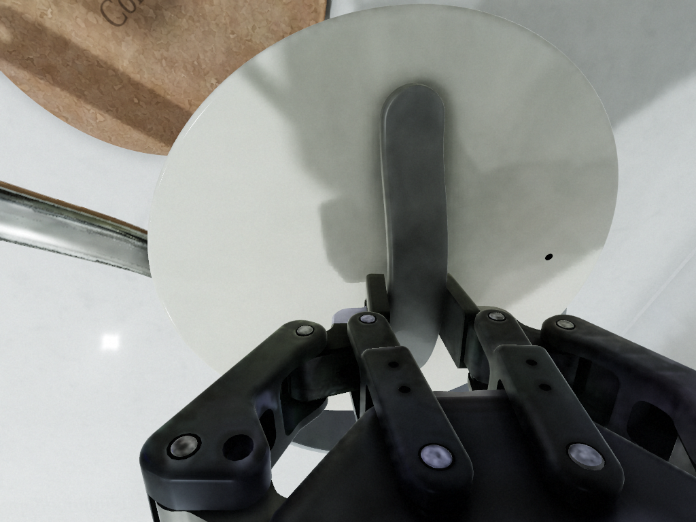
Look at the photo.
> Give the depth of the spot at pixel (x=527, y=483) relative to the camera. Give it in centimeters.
around 7.1 centimeters
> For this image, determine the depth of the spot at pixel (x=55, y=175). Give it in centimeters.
around 25.4 centimeters
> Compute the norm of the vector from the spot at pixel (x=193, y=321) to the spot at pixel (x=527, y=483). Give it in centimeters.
around 14.5 centimeters
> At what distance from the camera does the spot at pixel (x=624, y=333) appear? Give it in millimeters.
around 425 millimeters
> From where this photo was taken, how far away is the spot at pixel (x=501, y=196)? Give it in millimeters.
around 163 millimeters
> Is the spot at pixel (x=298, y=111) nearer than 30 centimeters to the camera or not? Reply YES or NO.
YES
